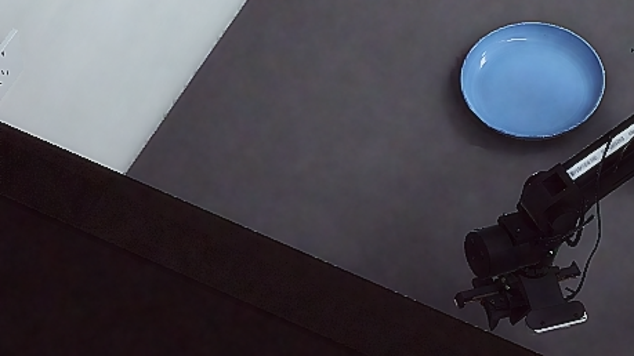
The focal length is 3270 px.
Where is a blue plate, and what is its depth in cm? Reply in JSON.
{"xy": [553, 71], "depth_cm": 450.5}
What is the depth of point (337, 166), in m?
4.410
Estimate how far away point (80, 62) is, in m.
4.135
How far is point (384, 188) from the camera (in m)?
4.386
